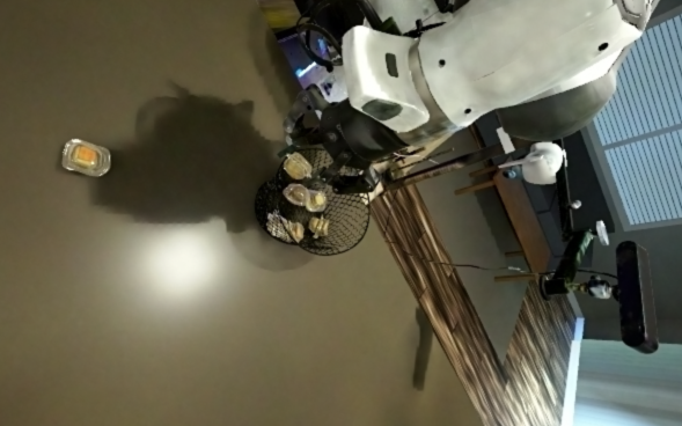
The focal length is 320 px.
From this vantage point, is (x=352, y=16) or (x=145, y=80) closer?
(x=145, y=80)

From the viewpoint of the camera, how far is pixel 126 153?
0.440 metres

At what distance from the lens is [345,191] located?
0.408 metres

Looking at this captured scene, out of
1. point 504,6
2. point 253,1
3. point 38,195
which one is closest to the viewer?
point 504,6

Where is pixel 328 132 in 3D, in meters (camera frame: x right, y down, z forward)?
(-0.014, -0.089, 0.357)

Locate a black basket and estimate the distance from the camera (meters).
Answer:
(308, 243), 0.607 meters

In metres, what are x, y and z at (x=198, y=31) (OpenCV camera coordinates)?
(-0.246, -0.312, 0.555)

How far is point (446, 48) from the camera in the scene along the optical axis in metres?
0.243

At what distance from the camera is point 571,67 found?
0.216 m

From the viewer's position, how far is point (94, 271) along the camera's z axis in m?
0.389

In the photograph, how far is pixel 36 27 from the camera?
402 mm

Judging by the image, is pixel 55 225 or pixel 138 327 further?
pixel 138 327

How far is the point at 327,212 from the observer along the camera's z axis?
666 millimetres

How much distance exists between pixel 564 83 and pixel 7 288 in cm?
58.6

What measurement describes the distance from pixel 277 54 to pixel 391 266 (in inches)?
20.88

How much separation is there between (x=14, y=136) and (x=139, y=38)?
22.2 cm

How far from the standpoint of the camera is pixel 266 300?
0.534 meters

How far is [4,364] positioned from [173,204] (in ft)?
0.784
